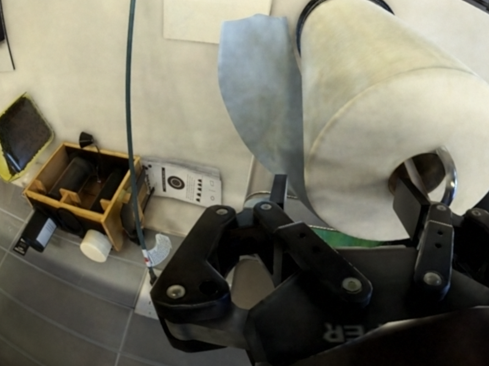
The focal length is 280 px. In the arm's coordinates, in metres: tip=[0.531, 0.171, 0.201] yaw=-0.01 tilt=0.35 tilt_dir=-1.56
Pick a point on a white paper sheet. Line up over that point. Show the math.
White paper sheet: at (195, 7)
Where the gripper would land: (315, 46)
Error right in the picture ≈ -0.192 m
Error up in the picture ≈ 0.061 m
Picture right, in the arm's axes = (cos(yaw), sin(yaw)) = (cos(-0.01), sin(-0.01)) = (1.000, -0.010)
Picture up, in the arm's axes = (-sin(yaw), cos(yaw)) = (0.010, 1.000)
Move = error right × picture right + error up × picture up = -0.192 × (1.000, -0.010) + 0.061 × (0.010, 1.000) = (-0.191, 0.063) m
New position = tip + move = (0.531, 0.171) + (-0.191, 0.063) = (0.340, 0.234) m
Distance to move = √((-0.191)² + 0.063²) = 0.201 m
Lined up to begin with (within 0.02 m)? 0.201 ≥ 0.02, so no
